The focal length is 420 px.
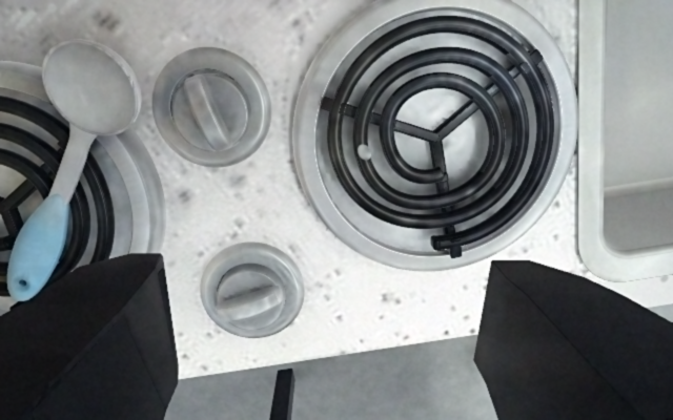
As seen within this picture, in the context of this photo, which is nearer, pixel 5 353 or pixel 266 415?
pixel 5 353

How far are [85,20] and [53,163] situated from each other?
65 mm

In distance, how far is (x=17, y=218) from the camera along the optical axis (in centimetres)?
19.8

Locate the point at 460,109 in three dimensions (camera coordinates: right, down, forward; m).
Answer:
(0.057, -0.046, 0.190)

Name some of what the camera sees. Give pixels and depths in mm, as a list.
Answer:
- blue-handled ladle [97, 105]: 177 mm
- hob knob [213, 99]: 183 mm

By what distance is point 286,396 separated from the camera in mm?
849

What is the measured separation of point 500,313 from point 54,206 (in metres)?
0.189

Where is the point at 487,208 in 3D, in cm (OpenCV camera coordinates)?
(7.1, -0.1, 19.4)

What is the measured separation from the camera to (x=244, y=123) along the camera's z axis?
187mm

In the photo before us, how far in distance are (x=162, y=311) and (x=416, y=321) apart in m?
0.185

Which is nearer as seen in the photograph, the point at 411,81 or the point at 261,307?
the point at 411,81

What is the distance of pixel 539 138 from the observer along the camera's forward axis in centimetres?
18.8

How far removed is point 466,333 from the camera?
0.765 ft

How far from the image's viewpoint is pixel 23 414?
0.122 feet

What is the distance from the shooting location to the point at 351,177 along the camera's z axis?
0.189 metres

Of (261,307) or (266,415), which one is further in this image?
(266,415)

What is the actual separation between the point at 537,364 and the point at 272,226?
0.558 ft

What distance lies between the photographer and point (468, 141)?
0.197m
